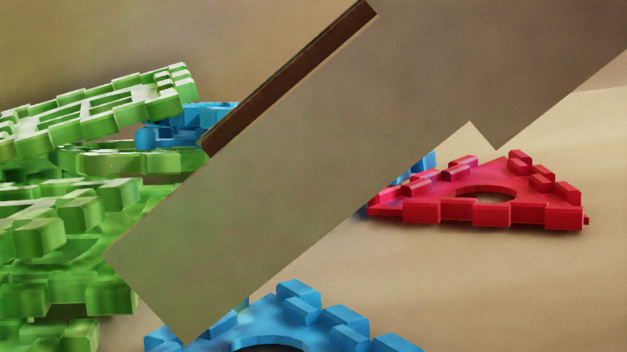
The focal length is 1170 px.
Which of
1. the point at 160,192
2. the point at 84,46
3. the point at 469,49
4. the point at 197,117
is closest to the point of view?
the point at 469,49

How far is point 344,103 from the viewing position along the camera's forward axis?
13.8 cm

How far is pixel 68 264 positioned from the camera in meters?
0.201

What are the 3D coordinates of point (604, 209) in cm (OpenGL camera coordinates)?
(6.2, -0.7, -24.8)

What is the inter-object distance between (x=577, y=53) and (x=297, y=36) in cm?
20.1

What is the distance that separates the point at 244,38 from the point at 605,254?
13.8cm

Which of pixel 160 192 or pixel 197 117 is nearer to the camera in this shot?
pixel 160 192

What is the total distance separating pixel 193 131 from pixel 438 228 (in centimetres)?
7.8

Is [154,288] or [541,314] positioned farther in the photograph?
[541,314]

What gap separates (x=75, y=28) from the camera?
308 mm

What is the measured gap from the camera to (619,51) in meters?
0.132

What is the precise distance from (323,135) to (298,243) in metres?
0.014

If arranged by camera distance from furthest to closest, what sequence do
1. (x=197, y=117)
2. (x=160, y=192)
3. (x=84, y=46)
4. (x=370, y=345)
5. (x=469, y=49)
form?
(x=84, y=46) → (x=197, y=117) → (x=160, y=192) → (x=370, y=345) → (x=469, y=49)

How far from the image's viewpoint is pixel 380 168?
140mm

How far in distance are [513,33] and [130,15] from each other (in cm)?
19.5

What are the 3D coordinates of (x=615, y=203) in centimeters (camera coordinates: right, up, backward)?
(6.5, -0.6, -25.2)

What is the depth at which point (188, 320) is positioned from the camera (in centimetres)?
15.0

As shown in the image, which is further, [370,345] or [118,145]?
[118,145]

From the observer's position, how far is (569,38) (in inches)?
5.21

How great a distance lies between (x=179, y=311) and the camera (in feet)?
0.492

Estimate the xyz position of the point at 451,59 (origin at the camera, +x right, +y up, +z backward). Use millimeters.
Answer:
(16, 13, -135)

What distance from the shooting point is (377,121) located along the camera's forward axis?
5.45 inches

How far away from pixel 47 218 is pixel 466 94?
0.075 meters
